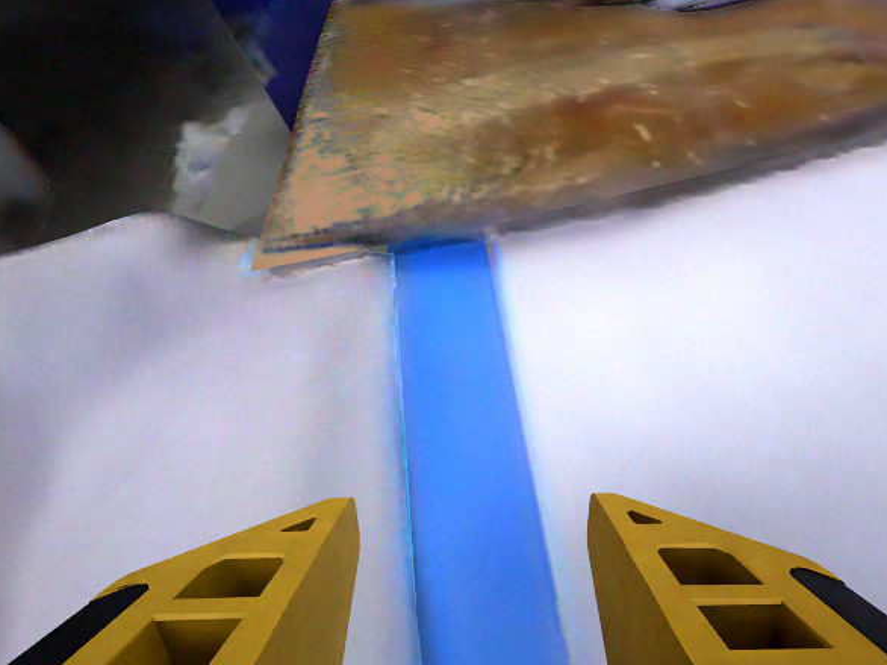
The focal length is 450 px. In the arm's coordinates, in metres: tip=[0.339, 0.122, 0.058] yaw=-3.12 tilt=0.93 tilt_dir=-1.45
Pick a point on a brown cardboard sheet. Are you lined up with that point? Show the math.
Brown cardboard sheet: pixel (397, 152)
Where the gripper would land if it went straight down: (510, 542)
Error right in the image ~ -0.065 m
Error up in the image ~ 0.234 m
Image right, in the arm's axes = (cos(yaw), sin(yaw)) = (cos(-3.12), sin(-3.12)) = (-1.000, -0.022)
Image up, in the arm's axes = (-sin(yaw), cos(yaw)) = (0.022, -1.000)
Move = error right * image right + error up * image up = -0.065 * (-1.000, -0.022) + 0.234 * (0.022, -1.000) = (0.070, -0.233) m
Target = tip + move = (0.339, 0.122) + (0.070, -0.233) = (0.409, -0.111) m
Distance to move = sqrt(0.070**2 + (-0.233)**2) = 0.243 m
Lined up (within 0.02 m)? 0.243 >= 0.02, so no
